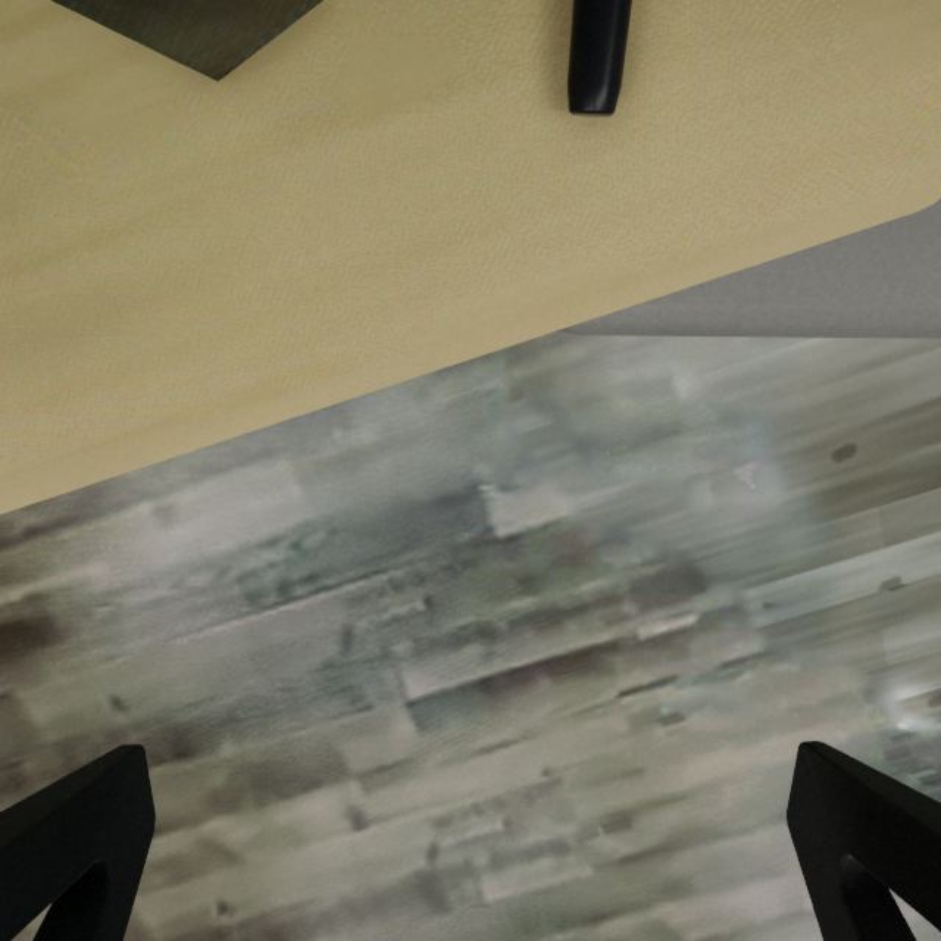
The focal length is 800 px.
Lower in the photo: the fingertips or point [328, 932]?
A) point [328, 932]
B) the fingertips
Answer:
A) point [328, 932]
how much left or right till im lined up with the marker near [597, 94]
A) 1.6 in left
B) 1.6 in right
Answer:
B) 1.6 in right
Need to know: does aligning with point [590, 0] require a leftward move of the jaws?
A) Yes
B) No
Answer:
B) No
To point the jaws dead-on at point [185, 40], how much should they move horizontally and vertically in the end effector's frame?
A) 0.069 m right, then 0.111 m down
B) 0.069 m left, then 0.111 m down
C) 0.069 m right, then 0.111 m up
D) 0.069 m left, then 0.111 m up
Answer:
D) 0.069 m left, then 0.111 m up
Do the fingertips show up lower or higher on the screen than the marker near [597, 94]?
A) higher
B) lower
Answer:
B) lower
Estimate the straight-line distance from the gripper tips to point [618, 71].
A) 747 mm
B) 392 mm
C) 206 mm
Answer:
C) 206 mm
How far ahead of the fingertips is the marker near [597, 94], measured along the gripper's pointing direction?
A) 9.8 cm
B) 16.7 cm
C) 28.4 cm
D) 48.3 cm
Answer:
B) 16.7 cm
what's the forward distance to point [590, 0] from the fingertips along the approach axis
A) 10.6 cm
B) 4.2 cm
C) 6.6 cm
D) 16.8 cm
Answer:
D) 16.8 cm
